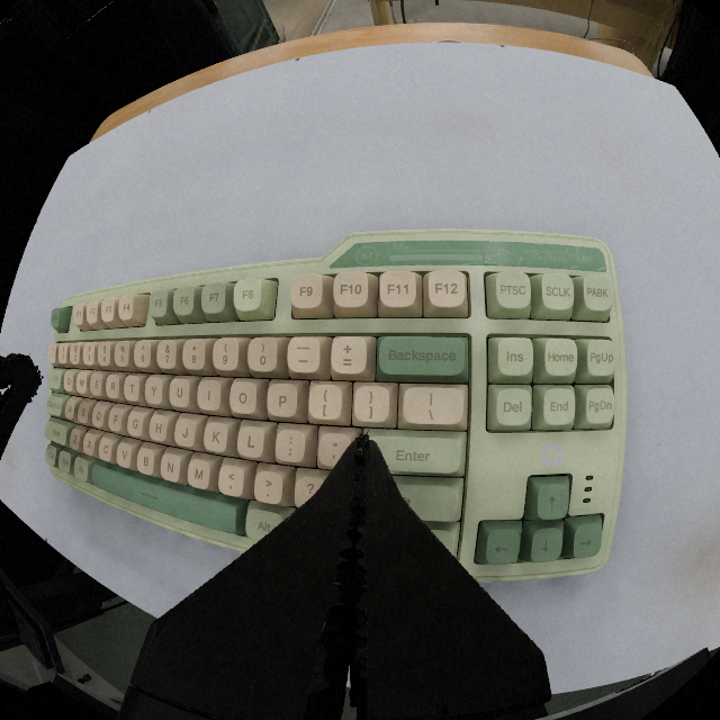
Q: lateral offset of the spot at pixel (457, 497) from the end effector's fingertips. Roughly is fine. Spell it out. four centimetres right
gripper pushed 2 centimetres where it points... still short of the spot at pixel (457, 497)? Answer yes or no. no
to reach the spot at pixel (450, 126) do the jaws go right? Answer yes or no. yes
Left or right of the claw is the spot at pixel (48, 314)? left
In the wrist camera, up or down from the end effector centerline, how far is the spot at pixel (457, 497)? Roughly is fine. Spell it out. three centimetres down
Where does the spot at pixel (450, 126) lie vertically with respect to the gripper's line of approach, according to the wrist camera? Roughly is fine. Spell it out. twelve centimetres up
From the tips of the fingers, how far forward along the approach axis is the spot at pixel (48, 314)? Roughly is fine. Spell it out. fifteen centimetres
